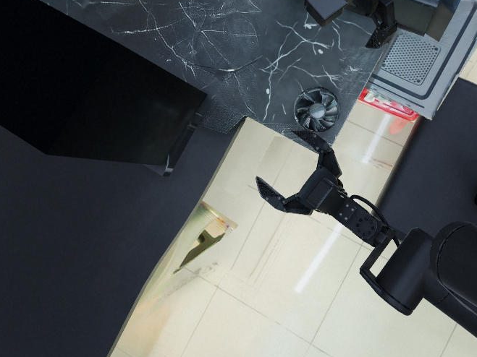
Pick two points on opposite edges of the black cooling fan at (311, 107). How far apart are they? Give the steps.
True size ~ 9.8 cm
Endpoints: (295, 101), (338, 117)
Size in pixels = sqrt((338 - 295)**2 + (117 - 101)**2) = 46 px
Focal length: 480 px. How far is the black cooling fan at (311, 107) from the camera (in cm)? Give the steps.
Depth = focal length * true size / size in pixels = 480 * 9.8 / 46 = 102.3 cm
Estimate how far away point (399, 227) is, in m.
1.538
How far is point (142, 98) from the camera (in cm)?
88.1
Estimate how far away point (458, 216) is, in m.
1.510
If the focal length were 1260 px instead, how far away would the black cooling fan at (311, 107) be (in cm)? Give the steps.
Depth = focal length * true size / size in pixels = 1260 * 9.8 / 46 = 268.4 cm
